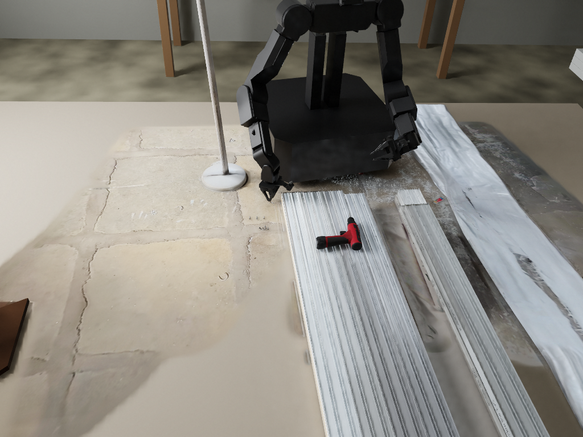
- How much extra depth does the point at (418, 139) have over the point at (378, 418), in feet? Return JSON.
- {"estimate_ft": 2.2}
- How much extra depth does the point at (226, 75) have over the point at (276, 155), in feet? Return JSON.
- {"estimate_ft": 3.1}
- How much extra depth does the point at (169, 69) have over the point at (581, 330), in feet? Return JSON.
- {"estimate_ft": 4.5}
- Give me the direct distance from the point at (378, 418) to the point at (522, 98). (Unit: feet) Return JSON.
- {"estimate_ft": 8.0}
